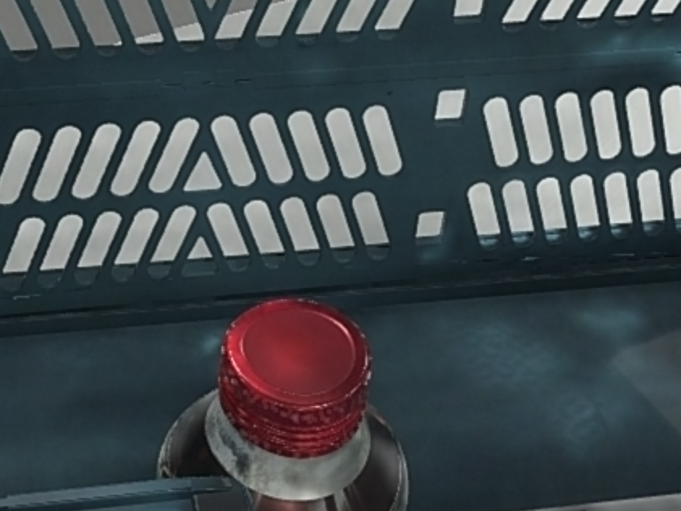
Operator: Camera-to-dark teal crate at x=23, y=495 range in centimetres? Just the number.
Robot: 19.0
Operator: What's the distance from my viewpoint to pixel x=329, y=396 in centimetres? Just the number.
Robot: 35.9
Operator: What is the distance between the camera and pixel x=185, y=23 in centimetres? Just the number.
Robot: 205.6
Operator: Tell me the distance from the viewpoint to pixel x=484, y=21. Use centimetres. Just the number.
Robot: 50.2
Operator: What's the distance to pixel x=173, y=309 from the camera position in centimetres? Just the number.
Robot: 55.2
Operator: Need depth of pixel x=230, y=482 from the camera. Use centimetres. Just the number.
Robot: 19.6
Operator: Are the camera and pixel x=128, y=259 more than 100 cm apart? (Y/N)
Robot: N
